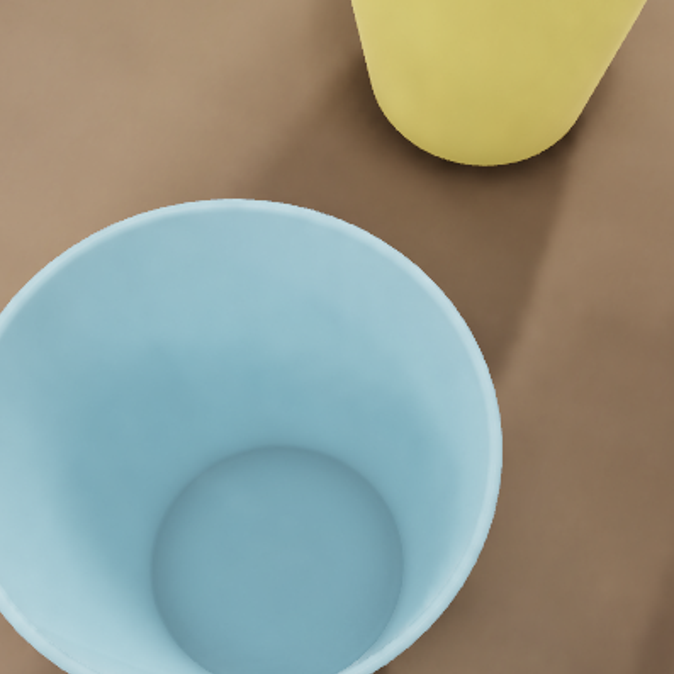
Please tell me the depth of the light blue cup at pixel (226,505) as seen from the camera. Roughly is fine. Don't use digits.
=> Twenty-four centimetres.
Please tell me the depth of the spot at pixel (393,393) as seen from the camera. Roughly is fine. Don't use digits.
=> Twenty centimetres.
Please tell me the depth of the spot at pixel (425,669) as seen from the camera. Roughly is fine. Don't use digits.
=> Twenty-three centimetres.
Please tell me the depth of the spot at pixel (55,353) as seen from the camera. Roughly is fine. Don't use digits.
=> Eighteen centimetres.
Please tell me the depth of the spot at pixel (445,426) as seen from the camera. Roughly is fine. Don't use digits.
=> Eighteen centimetres.
